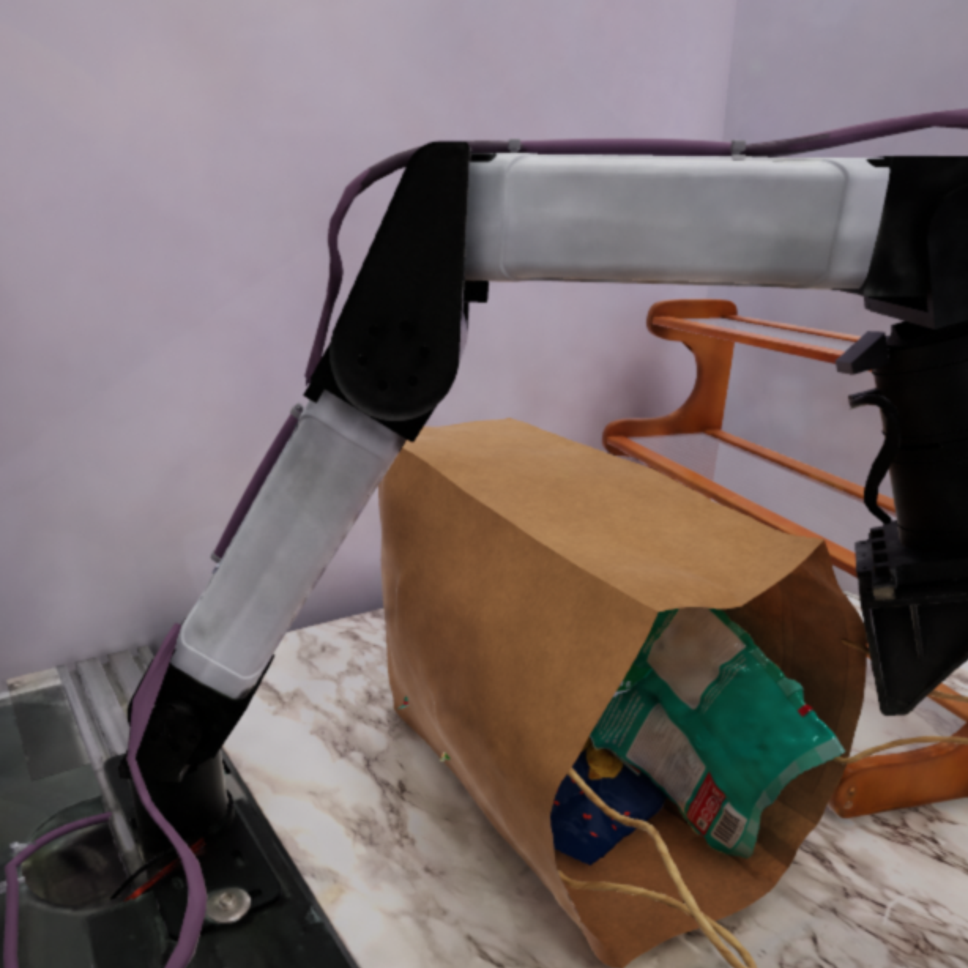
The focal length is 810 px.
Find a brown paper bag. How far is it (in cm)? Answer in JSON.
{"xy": [538, 587], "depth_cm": 44.3}
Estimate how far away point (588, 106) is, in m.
0.878
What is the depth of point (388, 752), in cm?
65.4
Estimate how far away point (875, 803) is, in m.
0.576
